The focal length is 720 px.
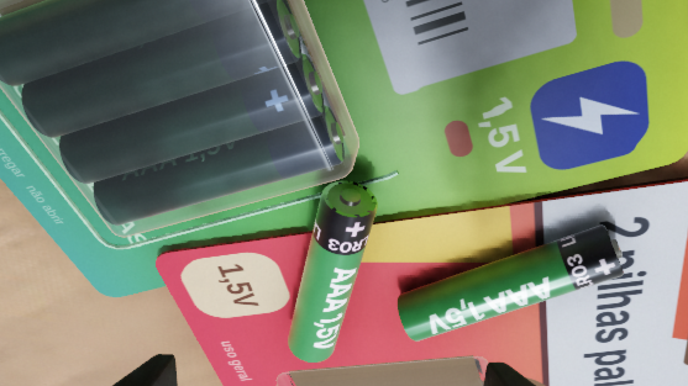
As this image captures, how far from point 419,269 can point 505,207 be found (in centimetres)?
2.3

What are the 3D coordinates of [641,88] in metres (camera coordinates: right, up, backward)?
(0.050, 0.018, -0.121)

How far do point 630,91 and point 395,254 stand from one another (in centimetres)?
5.4

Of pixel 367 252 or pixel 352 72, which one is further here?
pixel 367 252

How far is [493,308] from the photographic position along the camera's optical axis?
0.141m

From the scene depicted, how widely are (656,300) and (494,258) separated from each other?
39mm

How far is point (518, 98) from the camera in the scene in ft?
0.402

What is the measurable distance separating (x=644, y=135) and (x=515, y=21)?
3.5 cm

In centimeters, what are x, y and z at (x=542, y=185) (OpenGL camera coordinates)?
(3.7, 0.1, -13.6)

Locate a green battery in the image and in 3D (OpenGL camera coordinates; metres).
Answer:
(341,259), at (0.000, -0.012, -0.131)

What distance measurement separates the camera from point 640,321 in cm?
16.0

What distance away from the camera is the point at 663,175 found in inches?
5.43

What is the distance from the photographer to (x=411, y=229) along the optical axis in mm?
141

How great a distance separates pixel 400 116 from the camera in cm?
12.5

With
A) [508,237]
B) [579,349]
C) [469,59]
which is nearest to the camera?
[469,59]

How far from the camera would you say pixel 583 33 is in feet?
0.375

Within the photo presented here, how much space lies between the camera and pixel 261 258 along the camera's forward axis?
14.6 cm

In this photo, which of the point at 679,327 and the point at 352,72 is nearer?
the point at 352,72
